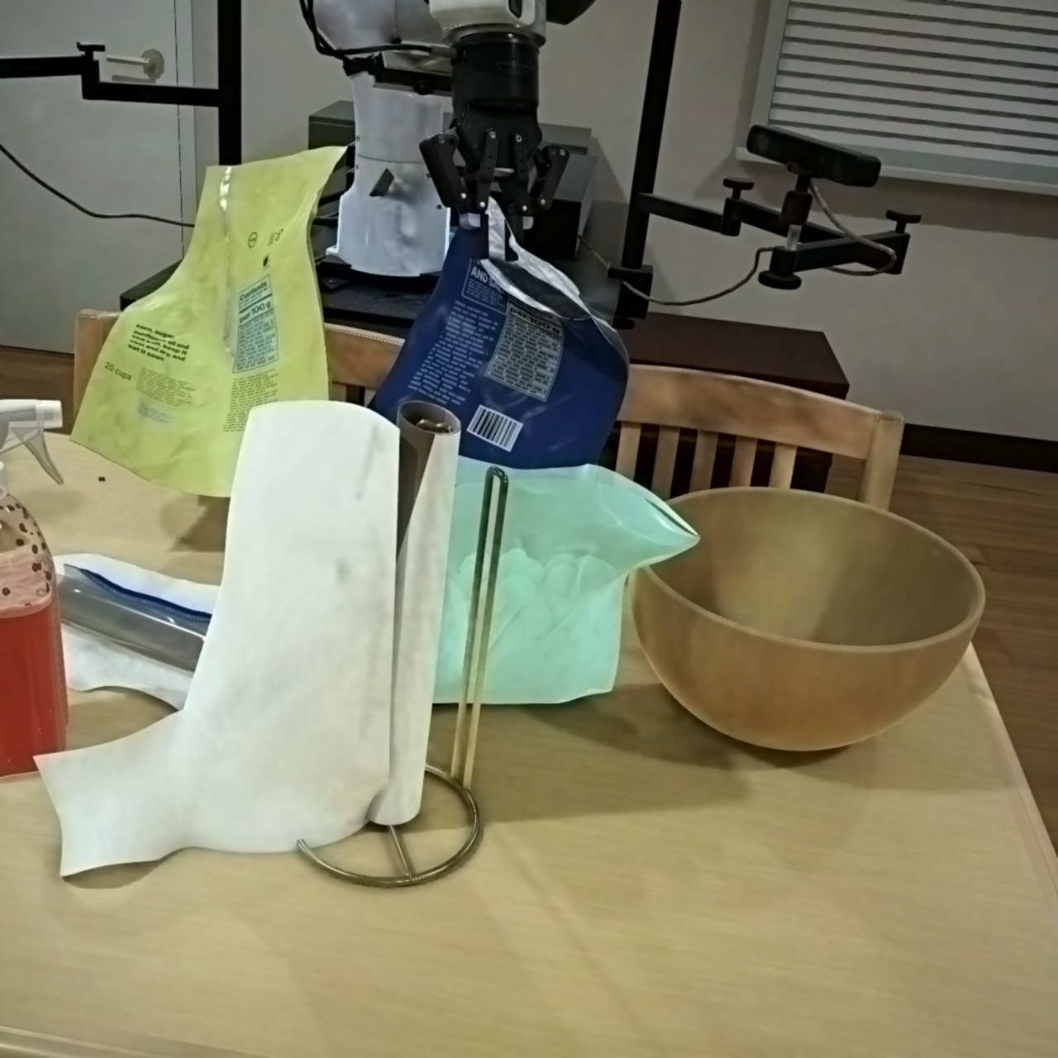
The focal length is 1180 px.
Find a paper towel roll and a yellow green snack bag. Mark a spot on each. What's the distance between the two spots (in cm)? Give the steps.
Paper towel roll: at (356, 526), depth ~ 68.4 cm
Yellow green snack bag: at (221, 323), depth ~ 112.1 cm
Difference in the image plane ~ 27.3 cm
Depth difference = 112.1 - 68.4 = 43.7 cm
Straight-line distance = sqrt(difference in the image plane**2 + depth difference**2) = sqrt(27.3**2 + 43.7**2) = 51.5 cm
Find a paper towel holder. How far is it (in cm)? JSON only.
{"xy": [462, 706], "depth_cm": 79.3}
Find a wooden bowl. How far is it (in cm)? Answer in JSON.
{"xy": [819, 612], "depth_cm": 101.5}
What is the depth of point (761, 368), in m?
2.810
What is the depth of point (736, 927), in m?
0.726
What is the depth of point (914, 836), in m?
0.820
